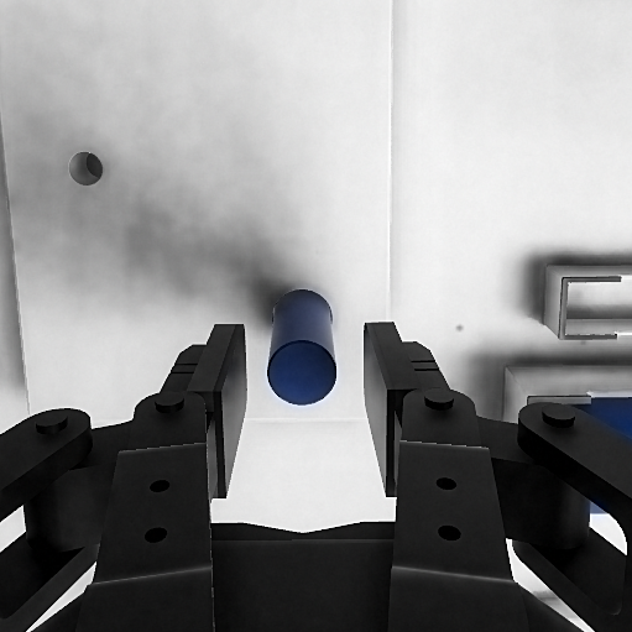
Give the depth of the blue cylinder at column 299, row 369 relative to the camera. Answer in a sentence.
The camera sees the blue cylinder at column 299, row 369 at a depth of 0.151 metres.
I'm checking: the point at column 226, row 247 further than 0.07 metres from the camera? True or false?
true
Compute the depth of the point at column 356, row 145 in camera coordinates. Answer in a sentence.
The camera sees the point at column 356, row 145 at a depth of 0.168 metres.
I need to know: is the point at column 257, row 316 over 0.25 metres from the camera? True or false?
false
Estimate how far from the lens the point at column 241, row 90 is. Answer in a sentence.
The camera's distance to the point at column 241, row 90 comes out to 0.162 metres.
